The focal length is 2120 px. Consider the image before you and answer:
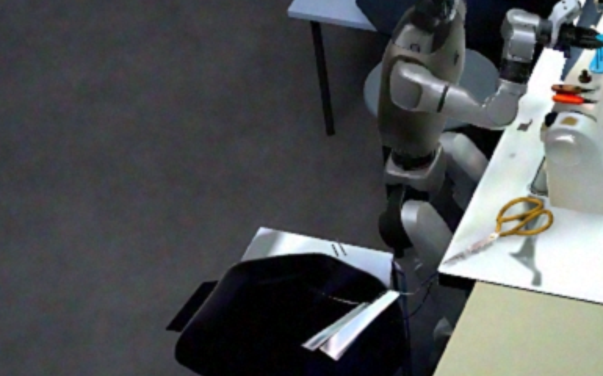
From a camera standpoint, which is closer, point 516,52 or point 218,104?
point 516,52

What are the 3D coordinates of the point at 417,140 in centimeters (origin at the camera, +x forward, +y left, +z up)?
(437.7, -24.0, 9.9)

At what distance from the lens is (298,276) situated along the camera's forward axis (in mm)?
4565

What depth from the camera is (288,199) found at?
559.2 centimetres

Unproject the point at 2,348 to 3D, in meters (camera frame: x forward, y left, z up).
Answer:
(5.304, 0.746, -0.400)

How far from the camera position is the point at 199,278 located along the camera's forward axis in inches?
212.97

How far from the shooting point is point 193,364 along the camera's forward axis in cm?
453.8

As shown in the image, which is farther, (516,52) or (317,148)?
(317,148)

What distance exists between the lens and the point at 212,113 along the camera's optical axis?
5.90 meters

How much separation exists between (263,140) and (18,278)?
2.572ft

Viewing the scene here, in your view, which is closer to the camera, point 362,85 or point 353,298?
point 353,298

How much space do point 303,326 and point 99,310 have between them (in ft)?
3.48

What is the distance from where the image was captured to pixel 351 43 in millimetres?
6061

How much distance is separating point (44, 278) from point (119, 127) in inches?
23.66

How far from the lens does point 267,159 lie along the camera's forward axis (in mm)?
5725

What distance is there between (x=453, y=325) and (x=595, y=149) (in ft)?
1.93

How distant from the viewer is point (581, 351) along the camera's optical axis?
405.3cm
